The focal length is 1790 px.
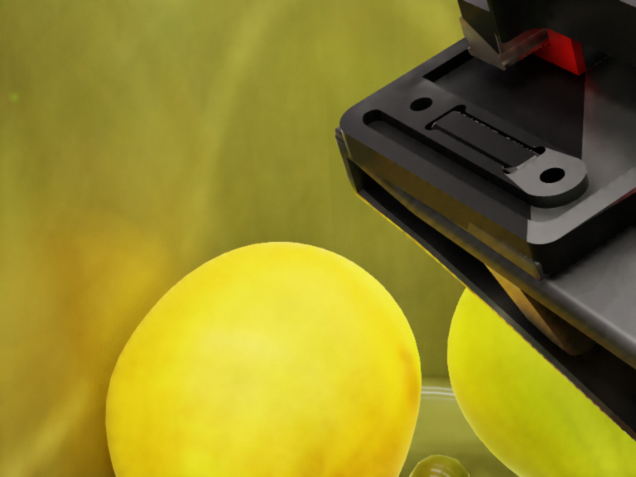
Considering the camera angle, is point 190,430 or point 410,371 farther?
point 410,371

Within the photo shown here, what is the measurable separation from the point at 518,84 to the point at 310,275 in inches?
5.18

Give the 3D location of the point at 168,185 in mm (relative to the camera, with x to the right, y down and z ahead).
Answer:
(-34, -12, 407)

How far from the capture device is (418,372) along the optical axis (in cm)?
39.1

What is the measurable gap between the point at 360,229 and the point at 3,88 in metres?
0.143

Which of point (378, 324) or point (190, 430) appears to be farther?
point (378, 324)

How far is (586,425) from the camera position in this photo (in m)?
0.370

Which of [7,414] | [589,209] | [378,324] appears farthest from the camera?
[378,324]

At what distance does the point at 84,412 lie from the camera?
1.257 feet

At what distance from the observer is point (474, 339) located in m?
0.387

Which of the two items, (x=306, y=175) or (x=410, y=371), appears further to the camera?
(x=306, y=175)

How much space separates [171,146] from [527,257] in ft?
0.624

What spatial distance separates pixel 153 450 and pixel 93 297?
0.040m

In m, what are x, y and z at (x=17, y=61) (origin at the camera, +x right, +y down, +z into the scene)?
(-0.059, -0.035, 0.349)

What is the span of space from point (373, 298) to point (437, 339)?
98 mm

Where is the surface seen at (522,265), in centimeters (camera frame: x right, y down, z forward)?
(2.6, 0.3, 22.9)

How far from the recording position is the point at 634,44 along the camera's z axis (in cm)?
23.4

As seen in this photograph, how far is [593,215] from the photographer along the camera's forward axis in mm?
225

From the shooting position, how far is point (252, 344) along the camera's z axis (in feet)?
1.192

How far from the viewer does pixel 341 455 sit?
0.362 meters

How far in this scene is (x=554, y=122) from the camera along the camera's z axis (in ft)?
0.813

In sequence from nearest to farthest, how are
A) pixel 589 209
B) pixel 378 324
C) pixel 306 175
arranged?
1. pixel 589 209
2. pixel 378 324
3. pixel 306 175

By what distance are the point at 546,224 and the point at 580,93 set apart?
0.106 feet
